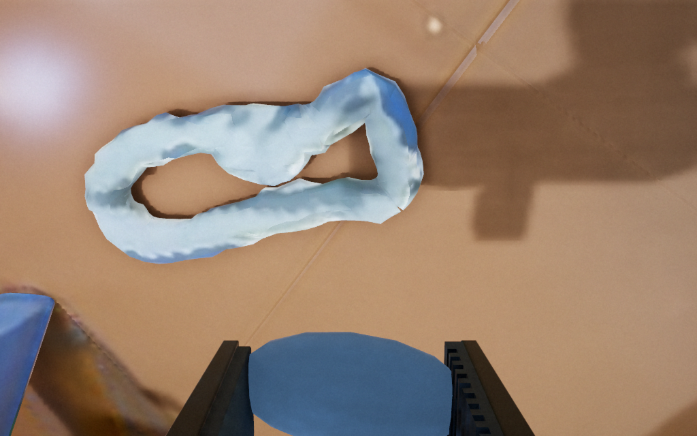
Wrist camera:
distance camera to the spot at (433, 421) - 0.132 m
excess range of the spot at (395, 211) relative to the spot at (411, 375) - 0.198 m
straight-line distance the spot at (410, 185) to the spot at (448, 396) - 0.193 m
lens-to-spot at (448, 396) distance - 0.131 m
